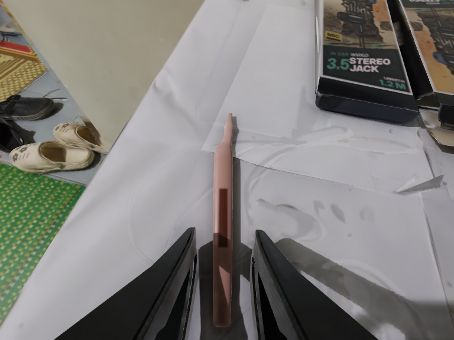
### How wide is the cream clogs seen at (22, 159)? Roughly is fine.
13 cm

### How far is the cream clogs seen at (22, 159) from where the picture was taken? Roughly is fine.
82 cm

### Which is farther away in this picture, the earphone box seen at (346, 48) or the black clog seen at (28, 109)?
the black clog

